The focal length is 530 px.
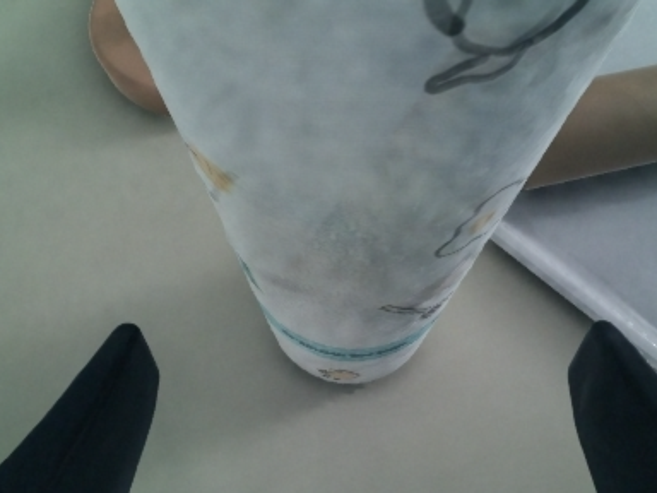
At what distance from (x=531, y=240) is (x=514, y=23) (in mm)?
236

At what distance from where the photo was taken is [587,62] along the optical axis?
65mm

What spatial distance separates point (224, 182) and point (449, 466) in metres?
0.19

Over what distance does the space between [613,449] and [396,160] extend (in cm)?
7.9

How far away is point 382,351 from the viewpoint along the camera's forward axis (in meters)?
0.19

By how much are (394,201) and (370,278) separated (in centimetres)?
3.4

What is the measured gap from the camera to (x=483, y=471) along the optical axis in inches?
9.21

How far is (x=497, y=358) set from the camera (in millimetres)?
252

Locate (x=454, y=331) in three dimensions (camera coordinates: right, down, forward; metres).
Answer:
(0.062, 0.042, 0.258)

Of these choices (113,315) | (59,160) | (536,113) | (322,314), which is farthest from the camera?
(59,160)

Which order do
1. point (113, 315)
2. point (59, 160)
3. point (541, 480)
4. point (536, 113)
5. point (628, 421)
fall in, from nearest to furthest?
1. point (536, 113)
2. point (628, 421)
3. point (541, 480)
4. point (113, 315)
5. point (59, 160)

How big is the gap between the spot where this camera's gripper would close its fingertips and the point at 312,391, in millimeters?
136

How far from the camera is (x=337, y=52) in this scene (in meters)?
0.05

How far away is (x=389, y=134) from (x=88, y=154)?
0.936 ft

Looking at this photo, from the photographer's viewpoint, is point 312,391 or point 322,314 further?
point 312,391

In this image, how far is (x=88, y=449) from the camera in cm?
9.9

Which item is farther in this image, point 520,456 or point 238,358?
point 238,358

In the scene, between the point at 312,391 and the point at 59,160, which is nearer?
the point at 312,391

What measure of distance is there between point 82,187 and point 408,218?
0.26m

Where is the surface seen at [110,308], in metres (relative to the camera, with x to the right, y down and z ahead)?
(-0.109, 0.031, 0.273)

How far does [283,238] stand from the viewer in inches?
4.03

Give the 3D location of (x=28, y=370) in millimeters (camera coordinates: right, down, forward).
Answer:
(-144, 60, 263)

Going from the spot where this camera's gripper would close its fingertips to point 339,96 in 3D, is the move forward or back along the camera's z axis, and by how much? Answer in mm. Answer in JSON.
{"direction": "back", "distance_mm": 65}

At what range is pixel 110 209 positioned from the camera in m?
0.29

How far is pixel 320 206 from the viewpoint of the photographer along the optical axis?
0.275 ft

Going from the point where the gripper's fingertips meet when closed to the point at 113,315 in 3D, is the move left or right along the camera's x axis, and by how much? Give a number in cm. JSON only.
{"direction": "left", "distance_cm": 11.5}

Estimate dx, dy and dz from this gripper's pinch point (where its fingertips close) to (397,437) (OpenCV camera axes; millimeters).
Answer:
(24, 63, 118)
